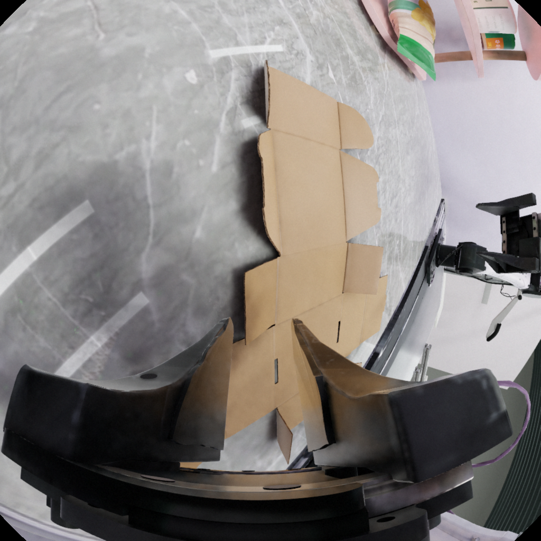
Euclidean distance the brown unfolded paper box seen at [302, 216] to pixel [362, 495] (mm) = 200
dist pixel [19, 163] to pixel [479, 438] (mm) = 177
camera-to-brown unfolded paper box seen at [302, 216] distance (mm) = 205
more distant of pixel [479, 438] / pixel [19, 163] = pixel [19, 163]
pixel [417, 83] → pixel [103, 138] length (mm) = 750
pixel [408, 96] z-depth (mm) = 403
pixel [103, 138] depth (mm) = 99
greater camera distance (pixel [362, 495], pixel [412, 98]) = pixel [412, 98]
